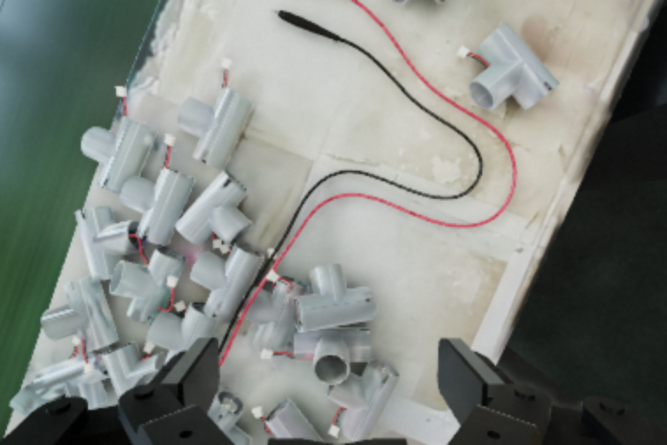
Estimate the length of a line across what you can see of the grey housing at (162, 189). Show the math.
Real size ≈ 5.8 cm
Endpoints: (132, 176), (186, 199)
Size in pixels = √((186 − 132)² + (199 − 176)²) = 59 px
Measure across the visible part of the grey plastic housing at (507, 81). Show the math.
Real size ≈ 7.2 cm
Endpoints: (478, 46), (530, 107)
Size in pixels = √((530 − 478)² + (107 − 46)²) = 80 px
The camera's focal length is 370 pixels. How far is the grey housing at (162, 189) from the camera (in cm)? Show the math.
Depth = focal length × real size ÷ size in pixels = 370 × 5.8 ÷ 59 = 36.4 cm
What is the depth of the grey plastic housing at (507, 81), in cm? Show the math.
Depth = focal length × real size ÷ size in pixels = 370 × 7.2 ÷ 80 = 33.3 cm
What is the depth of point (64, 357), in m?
0.404
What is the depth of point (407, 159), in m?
0.365
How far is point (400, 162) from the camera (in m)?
0.365
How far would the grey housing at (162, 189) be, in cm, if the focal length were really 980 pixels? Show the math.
Depth = focal length × real size ÷ size in pixels = 980 × 5.8 ÷ 59 = 96.3 cm
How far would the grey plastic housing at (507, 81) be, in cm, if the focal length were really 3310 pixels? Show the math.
Depth = focal length × real size ÷ size in pixels = 3310 × 7.2 ÷ 80 = 297.9 cm
